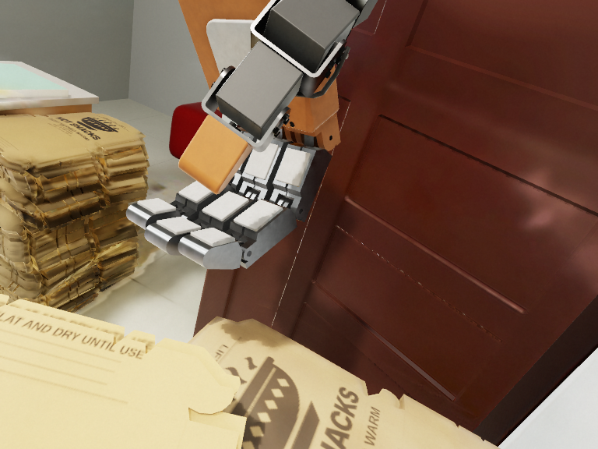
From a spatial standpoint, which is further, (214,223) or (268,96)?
(214,223)

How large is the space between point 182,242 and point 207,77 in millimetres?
157

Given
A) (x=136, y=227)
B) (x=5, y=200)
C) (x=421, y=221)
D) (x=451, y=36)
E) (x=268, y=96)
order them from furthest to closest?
(x=136, y=227), (x=5, y=200), (x=421, y=221), (x=451, y=36), (x=268, y=96)

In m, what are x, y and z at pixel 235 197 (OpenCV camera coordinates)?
(-0.056, -0.024, 0.319)

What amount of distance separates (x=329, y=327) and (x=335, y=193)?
0.977 feet

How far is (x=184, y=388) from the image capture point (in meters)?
0.195

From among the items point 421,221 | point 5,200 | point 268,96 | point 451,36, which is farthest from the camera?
point 5,200

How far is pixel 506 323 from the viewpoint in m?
0.545

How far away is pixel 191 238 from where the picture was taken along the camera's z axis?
25.7cm

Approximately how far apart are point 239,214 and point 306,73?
15.3cm

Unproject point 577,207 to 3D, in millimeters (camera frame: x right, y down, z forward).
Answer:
(358, -22, 466)

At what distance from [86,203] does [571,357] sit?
1080 millimetres

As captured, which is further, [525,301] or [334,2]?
[525,301]

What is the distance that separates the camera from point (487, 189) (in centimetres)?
53.1

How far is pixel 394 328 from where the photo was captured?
0.685 m

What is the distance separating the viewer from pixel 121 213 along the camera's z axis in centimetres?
118.7

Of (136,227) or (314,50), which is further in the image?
(136,227)

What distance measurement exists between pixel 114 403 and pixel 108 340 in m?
0.040

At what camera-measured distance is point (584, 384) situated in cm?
40.6

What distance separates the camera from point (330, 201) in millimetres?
718

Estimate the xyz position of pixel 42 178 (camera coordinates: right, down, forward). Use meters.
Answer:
(-0.600, -0.107, 0.848)

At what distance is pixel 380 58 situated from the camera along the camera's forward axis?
59.4 cm

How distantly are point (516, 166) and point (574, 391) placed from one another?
0.283 meters
